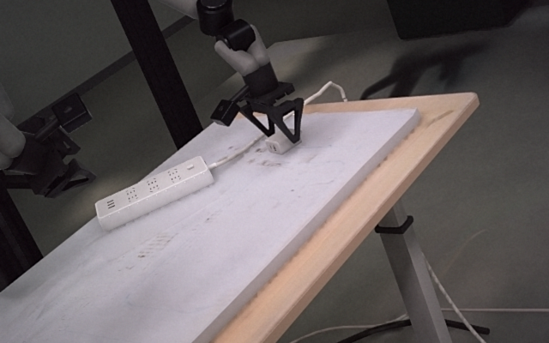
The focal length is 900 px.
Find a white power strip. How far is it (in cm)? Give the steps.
Location: (141, 197)
Edges: (97, 218), (216, 164)
Size in the image = √((216 − 97)² + (218 − 164)²) = 131 px
Physical size ≈ 23.4 cm
Distance from the camera = focal length × physical size ÷ size in the image = 900 × 23.4 ÷ 131 = 160.8 cm
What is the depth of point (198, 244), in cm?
140.9
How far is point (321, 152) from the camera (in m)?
1.558
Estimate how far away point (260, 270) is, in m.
1.266
